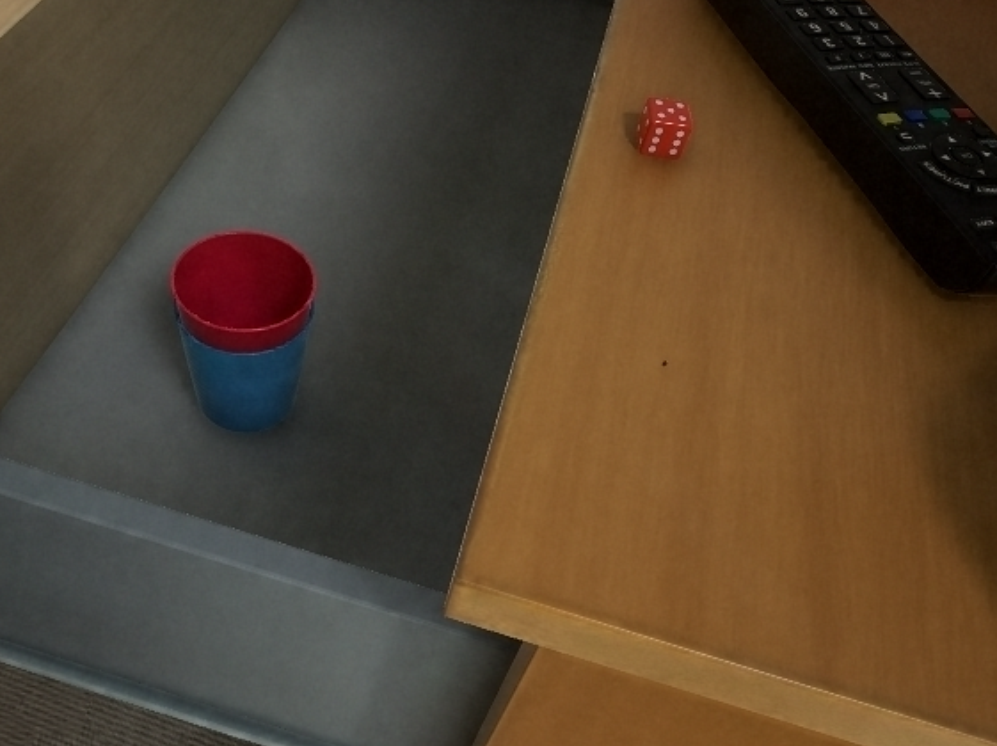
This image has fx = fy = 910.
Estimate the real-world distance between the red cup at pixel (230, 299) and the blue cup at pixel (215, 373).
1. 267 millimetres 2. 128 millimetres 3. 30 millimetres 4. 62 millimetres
4.

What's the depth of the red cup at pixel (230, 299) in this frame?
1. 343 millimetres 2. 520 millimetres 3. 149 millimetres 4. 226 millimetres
2.

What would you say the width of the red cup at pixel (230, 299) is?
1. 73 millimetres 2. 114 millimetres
1.

